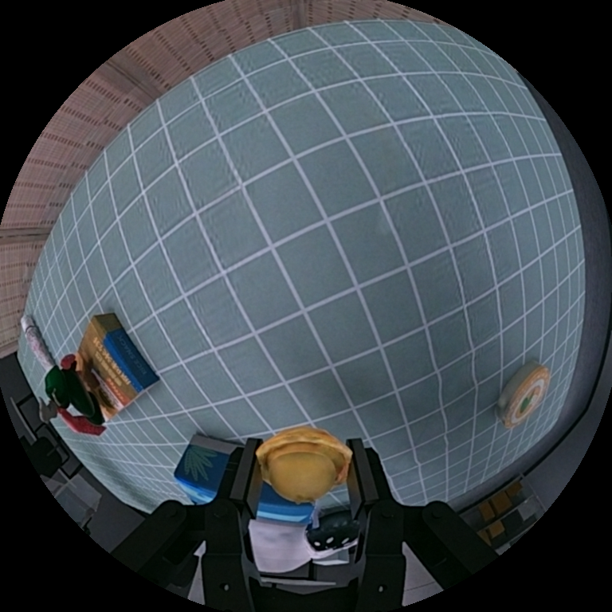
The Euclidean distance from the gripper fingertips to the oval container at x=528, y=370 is 243 mm.
